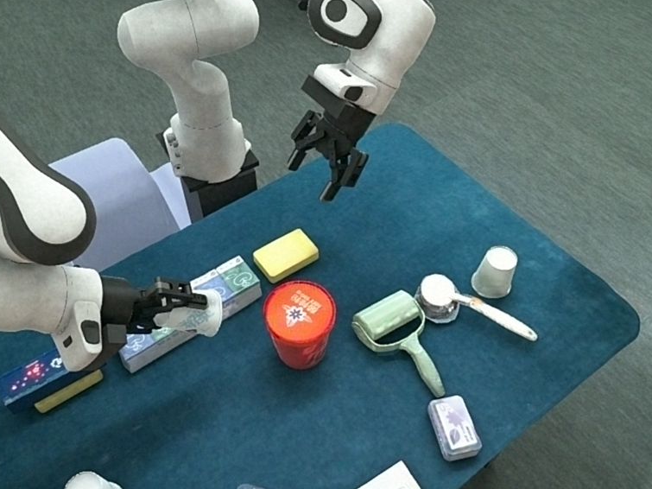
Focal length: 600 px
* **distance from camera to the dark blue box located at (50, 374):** 37.6 in
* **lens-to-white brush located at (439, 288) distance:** 43.4 in
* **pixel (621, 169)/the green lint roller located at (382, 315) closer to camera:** the green lint roller located at (382, 315)
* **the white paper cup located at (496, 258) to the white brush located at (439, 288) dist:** 4.6 in
